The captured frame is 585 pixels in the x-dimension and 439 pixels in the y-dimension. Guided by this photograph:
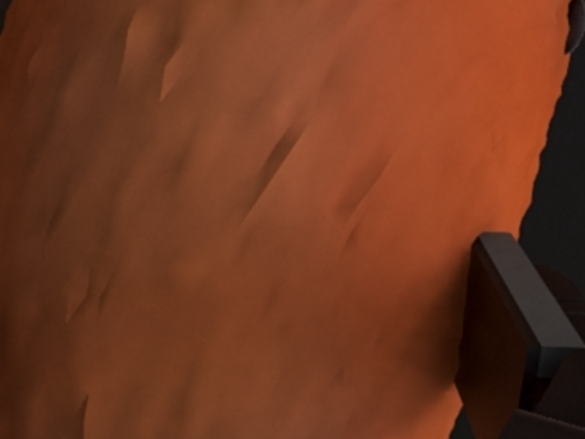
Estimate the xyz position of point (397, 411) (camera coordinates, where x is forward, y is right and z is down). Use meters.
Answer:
(0.135, 0.014, 0.025)

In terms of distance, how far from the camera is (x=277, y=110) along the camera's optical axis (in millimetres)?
121

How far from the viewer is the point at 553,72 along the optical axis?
0.557ft

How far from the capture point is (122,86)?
0.399 feet

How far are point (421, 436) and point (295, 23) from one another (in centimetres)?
6.1

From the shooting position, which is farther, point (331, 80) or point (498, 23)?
point (498, 23)

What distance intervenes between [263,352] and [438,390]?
0.118 feet

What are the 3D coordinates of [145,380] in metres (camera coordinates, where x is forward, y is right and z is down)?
(0.117, -0.017, 0.018)

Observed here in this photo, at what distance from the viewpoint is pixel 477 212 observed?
0.478ft

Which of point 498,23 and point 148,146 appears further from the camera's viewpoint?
point 498,23

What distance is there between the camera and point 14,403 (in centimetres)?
12.2

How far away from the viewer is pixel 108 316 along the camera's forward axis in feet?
0.383

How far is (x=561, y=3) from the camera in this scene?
168 millimetres

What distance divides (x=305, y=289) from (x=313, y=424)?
0.016 metres

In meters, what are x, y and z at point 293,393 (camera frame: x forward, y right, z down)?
(0.121, 0.000, 0.020)

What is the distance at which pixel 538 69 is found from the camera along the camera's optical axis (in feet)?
0.531

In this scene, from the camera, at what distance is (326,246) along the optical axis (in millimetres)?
122

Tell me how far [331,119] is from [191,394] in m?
0.037

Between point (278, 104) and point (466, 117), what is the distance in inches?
1.28
